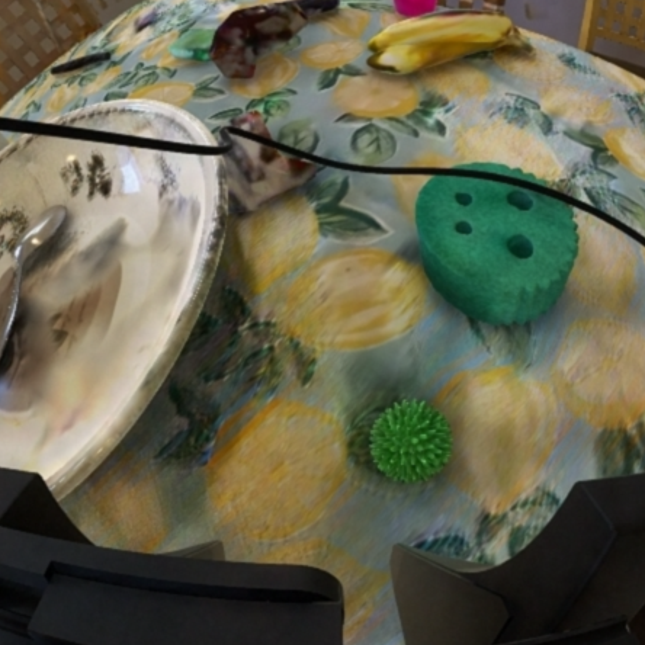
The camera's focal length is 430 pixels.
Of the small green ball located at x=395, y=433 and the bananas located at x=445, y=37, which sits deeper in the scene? The bananas is the farther one.
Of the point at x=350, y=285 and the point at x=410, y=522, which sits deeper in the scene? The point at x=350, y=285 is the farther one.
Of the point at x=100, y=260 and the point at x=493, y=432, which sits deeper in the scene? The point at x=100, y=260 is the farther one.
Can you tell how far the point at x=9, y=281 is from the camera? Close to 30 cm.
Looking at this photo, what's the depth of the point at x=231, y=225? It's about 29 cm away.
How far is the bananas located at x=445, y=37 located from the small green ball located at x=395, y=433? Best guess: 35 cm.
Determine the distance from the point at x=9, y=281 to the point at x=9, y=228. My estimate is 6 cm.
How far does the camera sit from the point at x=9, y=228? It's roughly 31 cm from the lens.
